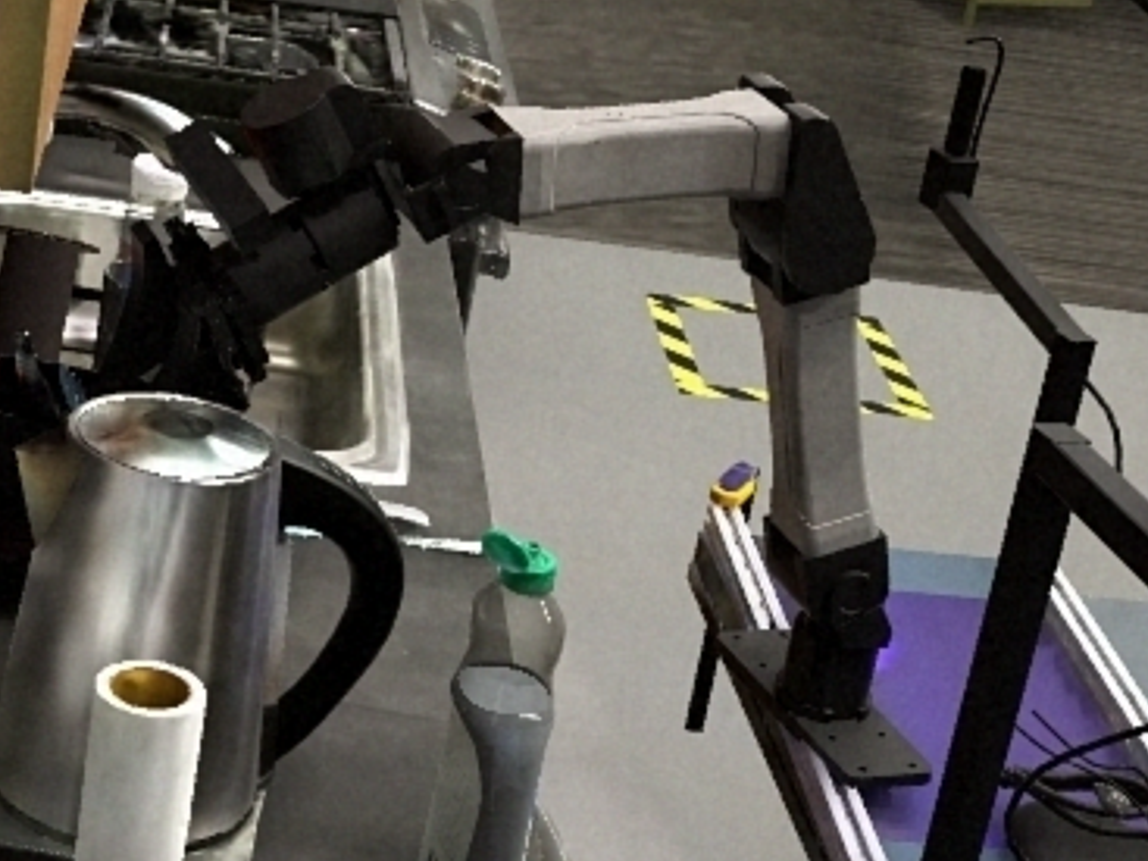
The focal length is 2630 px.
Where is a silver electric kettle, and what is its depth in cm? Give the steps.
Location: (154, 518)
Edges: (19, 610), (381, 645)
Size in the image = sqrt((381 - 19)^2 + (645 - 610)^2) = 364 px
Actual size: about 21.0 cm
Distance from the camera = focal length * actual size / size in the image = 2630 * 21.0 / 364 = 151.7 cm
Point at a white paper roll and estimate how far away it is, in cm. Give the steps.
Location: (154, 752)
Edges: (75, 841), (184, 854)
Size in the image = sqrt((184 - 75)^2 + (854 - 841)^2) = 110 px
Actual size: about 5.2 cm
Distance from the camera = focal length * actual size / size in the image = 2630 * 5.2 / 110 = 124.3 cm
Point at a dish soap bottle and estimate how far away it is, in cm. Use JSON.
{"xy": [489, 809], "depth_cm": 140.2}
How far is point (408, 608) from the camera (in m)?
1.797
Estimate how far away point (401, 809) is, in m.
1.557
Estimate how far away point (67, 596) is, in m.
1.413
